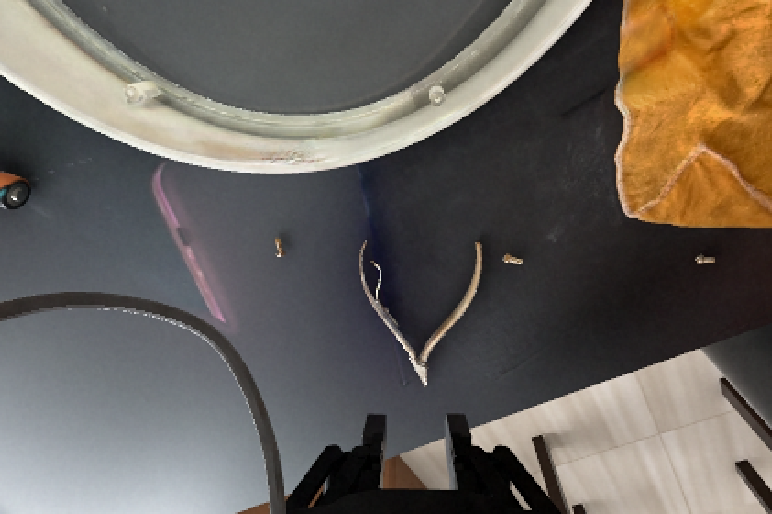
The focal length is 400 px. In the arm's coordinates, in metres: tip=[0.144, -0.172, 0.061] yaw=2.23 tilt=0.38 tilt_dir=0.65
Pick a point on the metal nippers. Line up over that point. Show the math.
Metal nippers: pixel (441, 331)
Spot straight below the gripper: (414, 362)
Gap right in the picture ≈ 0.013 m
Gap up in the picture ≈ 0.020 m
Picture right, in the arm's axes = (cos(yaw), sin(yaw)) = (cos(2.23), sin(2.23)) = (-0.612, 0.790)
Picture up, in the arm's axes = (-sin(yaw), cos(yaw)) = (-0.790, -0.612)
Move = gap right × picture right + gap up × picture up = 0.013 × (-0.612, 0.790) + 0.020 × (-0.790, -0.612) = (-0.024, -0.002) m
Target = tip + move = (0.144, -0.172) + (-0.024, -0.002) = (0.120, -0.174) m
Distance to move = √((-0.024)² + (-0.002)²) = 0.024 m
Lined up to begin with (within 0.02 m)? 0.024 ≥ 0.02, so no
